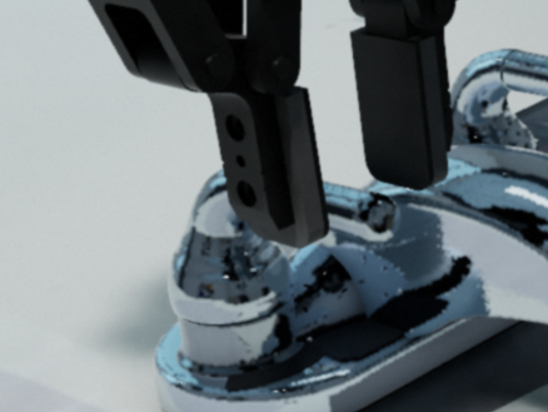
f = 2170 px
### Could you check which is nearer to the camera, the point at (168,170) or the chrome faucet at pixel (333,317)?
the chrome faucet at pixel (333,317)

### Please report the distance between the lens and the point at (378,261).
57.2 cm

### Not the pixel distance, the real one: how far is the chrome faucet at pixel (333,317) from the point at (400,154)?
7.6 cm

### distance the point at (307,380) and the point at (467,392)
4.3 cm

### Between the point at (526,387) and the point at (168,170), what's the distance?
22.3 cm

